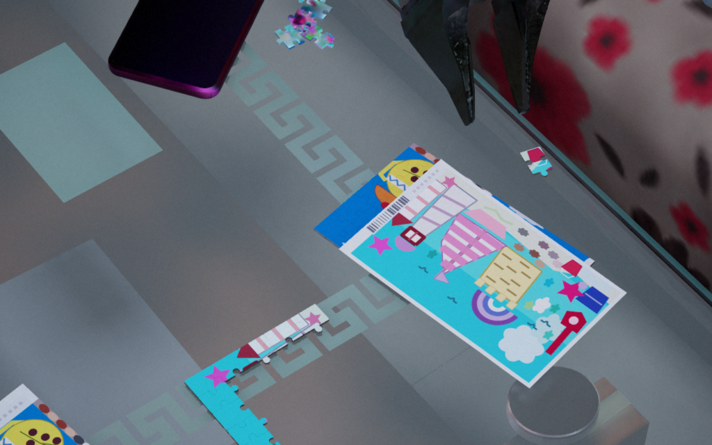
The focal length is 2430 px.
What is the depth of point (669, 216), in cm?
182.3
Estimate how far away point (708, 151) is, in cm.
175.2
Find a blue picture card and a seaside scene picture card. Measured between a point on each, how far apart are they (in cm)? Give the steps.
Blue picture card: at (419, 158), depth ≈ 164.5 cm
Seaside scene picture card: at (421, 252), depth ≈ 159.3 cm
Offset across the image ≈ 6.3 cm
Depth offset = 164.5 - 159.3 = 5.2 cm
Total distance = √(offset across the image² + depth offset²) = √(6.3² + 5.2²) = 8.2 cm
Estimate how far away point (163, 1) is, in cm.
171.8
